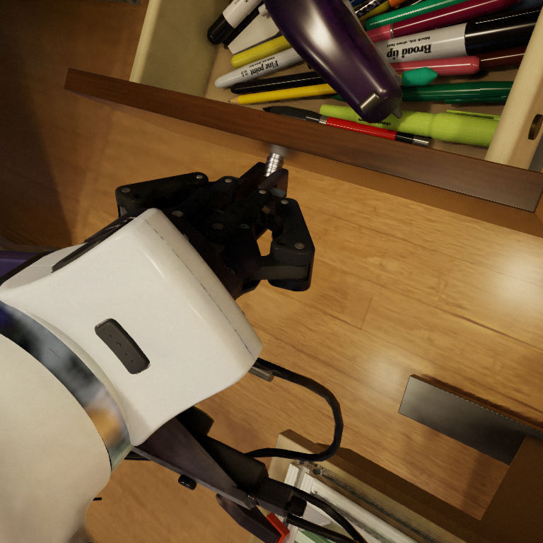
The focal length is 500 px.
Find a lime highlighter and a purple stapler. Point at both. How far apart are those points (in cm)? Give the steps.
Lime highlighter: pixel (407, 125), depth ~ 33.5 cm
Purple stapler: pixel (345, 67), depth ~ 30.7 cm
Gap in the image plane ~ 5.4 cm
Depth gap = 33.5 - 30.7 = 2.8 cm
Total distance = sqrt(gap in the image plane**2 + depth gap**2) = sqrt(5.4**2 + 2.8**2) = 6.1 cm
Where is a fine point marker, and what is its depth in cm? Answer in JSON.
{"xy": [267, 64], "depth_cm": 40.4}
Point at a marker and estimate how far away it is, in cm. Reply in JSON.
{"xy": [219, 35], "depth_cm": 42.2}
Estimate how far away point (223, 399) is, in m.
1.65
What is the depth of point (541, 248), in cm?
115.5
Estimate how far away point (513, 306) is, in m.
1.18
